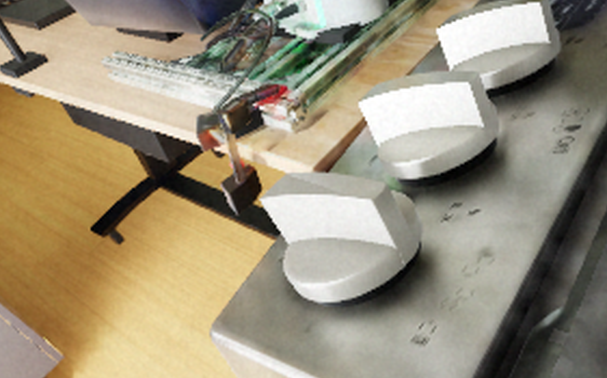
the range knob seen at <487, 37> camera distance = 225 mm
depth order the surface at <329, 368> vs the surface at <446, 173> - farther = The surface at <446, 173>
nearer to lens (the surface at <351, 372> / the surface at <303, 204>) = The surface at <351, 372>
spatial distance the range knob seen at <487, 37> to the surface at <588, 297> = 154 mm
